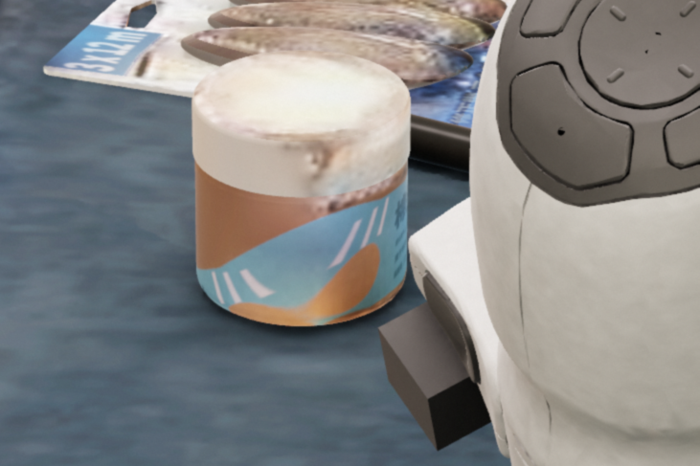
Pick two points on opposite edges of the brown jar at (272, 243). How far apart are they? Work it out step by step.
Real size ≈ 7.1 cm
Endpoints: (196, 243), (406, 243)
Size in pixels = 406 − 196 = 210 px
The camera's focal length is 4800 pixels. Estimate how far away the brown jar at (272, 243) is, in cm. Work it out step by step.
Distance = focal length × real size ÷ size in pixels = 4800 × 7.1 ÷ 210 = 162.3 cm
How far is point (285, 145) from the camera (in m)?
1.588
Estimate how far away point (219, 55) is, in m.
1.805
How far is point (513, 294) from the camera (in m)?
1.053
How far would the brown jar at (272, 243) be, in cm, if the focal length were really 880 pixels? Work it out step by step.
Distance = focal length × real size ÷ size in pixels = 880 × 7.1 ÷ 210 = 29.8 cm
